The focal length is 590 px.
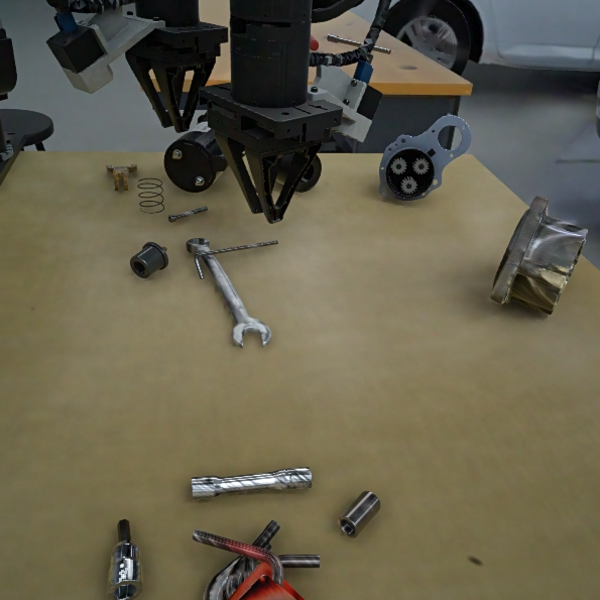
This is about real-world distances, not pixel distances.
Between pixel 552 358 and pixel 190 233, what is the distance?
365 millimetres

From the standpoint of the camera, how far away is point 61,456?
0.357 metres

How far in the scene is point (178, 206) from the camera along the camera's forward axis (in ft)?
2.187

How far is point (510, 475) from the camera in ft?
1.187

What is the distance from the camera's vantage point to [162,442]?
1.215 ft

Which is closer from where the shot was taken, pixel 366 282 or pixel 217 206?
pixel 366 282

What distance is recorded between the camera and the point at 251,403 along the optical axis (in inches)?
15.88

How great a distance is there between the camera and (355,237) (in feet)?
2.050

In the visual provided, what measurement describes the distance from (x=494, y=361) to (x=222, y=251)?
262 millimetres

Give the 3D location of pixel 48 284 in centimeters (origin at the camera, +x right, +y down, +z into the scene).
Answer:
(-21.8, -1.3, 51.5)

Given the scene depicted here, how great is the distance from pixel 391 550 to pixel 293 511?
0.057 metres

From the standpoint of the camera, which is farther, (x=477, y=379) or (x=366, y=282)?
(x=366, y=282)

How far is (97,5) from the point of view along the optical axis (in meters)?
0.486

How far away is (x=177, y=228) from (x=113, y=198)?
0.359ft

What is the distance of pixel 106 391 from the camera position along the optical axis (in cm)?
40.6

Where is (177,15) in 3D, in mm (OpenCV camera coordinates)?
(-108, -253, 526)

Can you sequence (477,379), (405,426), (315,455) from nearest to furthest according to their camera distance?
(315,455) → (405,426) → (477,379)
